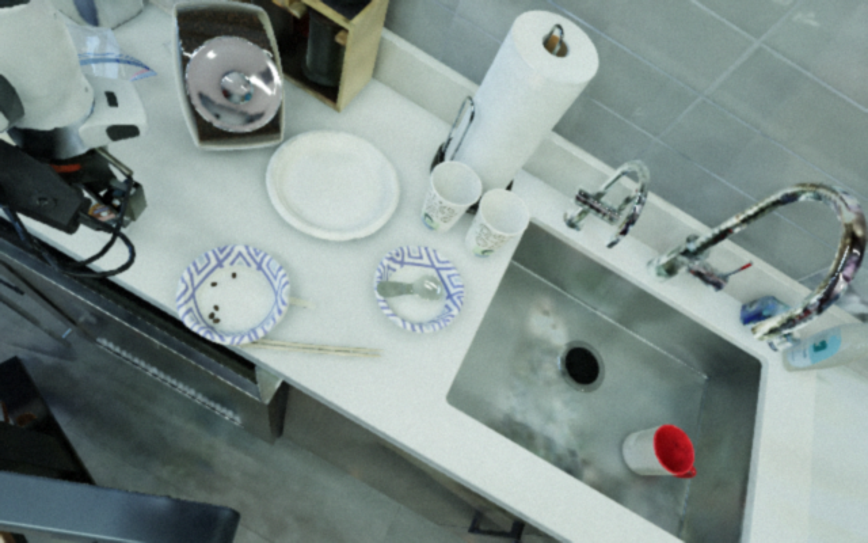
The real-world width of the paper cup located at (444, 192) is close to 79 mm.
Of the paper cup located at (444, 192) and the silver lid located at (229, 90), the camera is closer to the silver lid.
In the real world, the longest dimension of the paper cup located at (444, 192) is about 125 mm.
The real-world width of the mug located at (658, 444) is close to 89 mm.
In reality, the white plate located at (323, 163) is 225 mm wide.
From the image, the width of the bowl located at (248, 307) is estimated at 152 mm.
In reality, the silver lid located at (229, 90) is 128 mm wide.
